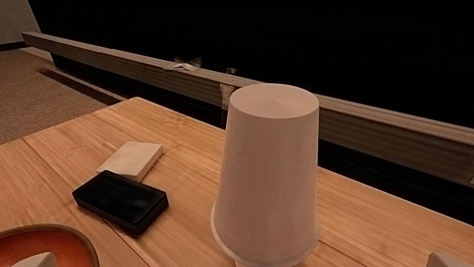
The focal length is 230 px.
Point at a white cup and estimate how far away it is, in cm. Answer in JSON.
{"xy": [273, 221], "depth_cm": 16.9}
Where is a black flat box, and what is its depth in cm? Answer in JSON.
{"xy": [120, 202], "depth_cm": 32.7}
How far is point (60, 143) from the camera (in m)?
0.508
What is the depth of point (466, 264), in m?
0.068
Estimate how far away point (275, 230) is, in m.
0.172
